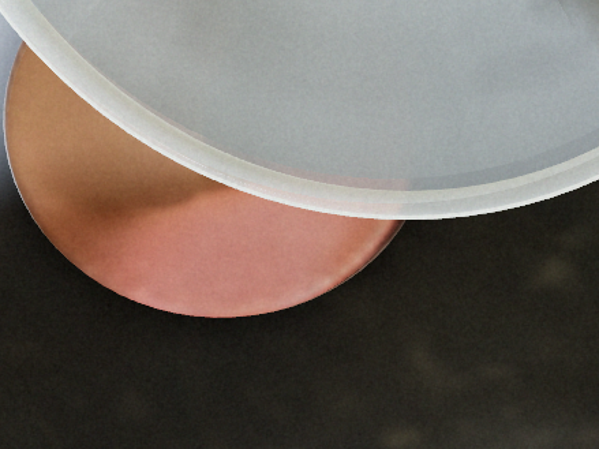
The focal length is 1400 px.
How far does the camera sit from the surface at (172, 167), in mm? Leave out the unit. 191
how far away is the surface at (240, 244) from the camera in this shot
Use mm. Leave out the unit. 195
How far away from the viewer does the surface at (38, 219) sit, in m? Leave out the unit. 0.196
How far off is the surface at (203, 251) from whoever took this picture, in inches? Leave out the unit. 7.7
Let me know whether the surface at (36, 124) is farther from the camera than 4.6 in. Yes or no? yes
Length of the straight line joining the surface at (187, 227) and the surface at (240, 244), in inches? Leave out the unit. 0.3
